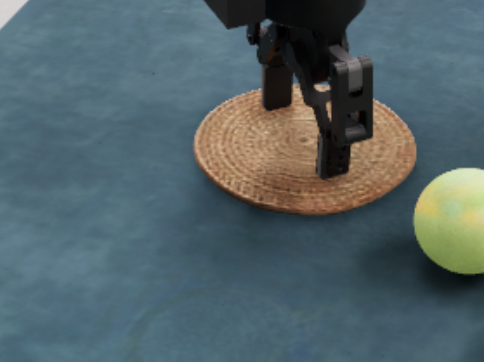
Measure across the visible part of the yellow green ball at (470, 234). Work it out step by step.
Actual size ~ 6.4 cm
Edges: (470, 168), (470, 273)
Size in pixels = 273 - 168 = 105 px
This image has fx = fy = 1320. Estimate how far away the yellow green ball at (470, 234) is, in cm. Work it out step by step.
Distance = focal length * actual size / size in pixels = 1320 * 6.4 / 105 = 80.5 cm
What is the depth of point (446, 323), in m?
0.796
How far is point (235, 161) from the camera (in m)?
0.935
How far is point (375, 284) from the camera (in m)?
0.828
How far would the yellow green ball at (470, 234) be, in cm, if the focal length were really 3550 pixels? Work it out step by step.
Distance = focal length * actual size / size in pixels = 3550 * 6.4 / 105 = 216.4 cm
